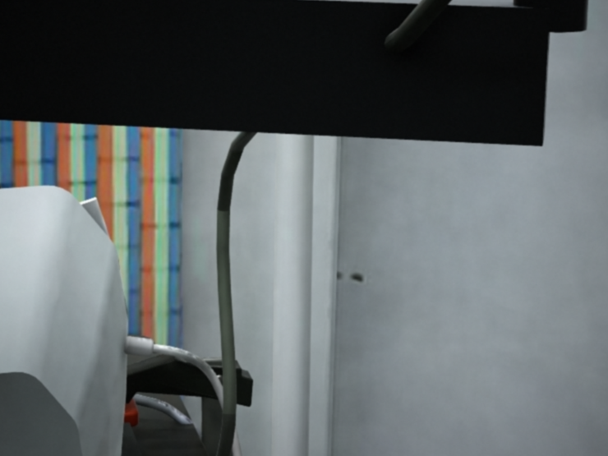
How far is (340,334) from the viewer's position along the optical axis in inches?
81.42

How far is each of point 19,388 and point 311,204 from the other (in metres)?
0.935

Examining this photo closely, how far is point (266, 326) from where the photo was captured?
1.914 meters

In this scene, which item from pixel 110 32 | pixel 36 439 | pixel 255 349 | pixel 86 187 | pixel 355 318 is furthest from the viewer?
pixel 355 318

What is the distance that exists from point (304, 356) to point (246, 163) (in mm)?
334

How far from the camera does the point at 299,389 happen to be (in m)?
1.595

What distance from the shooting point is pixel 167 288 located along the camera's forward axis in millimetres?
1789

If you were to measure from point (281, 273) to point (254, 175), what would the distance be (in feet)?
1.015

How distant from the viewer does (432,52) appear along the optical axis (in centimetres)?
38.6

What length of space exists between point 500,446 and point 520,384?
0.261 feet

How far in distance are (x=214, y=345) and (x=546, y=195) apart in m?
0.441

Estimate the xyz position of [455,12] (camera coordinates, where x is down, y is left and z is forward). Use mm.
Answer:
(-46, -32, 384)

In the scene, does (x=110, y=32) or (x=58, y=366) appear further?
(x=58, y=366)

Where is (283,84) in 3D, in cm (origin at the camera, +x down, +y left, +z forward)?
(-3.1, 0.4, 39.2)

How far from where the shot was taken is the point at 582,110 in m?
2.062

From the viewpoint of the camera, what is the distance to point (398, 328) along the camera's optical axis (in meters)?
2.080

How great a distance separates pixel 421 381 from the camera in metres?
2.102

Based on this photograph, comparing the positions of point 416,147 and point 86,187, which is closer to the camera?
point 86,187

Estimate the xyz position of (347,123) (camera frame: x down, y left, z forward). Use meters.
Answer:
(-0.023, -0.009, 0.392)

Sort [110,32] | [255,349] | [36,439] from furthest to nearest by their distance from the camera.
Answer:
[255,349]
[36,439]
[110,32]

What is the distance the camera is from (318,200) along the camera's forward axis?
6.169ft

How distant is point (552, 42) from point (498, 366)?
15.10 inches
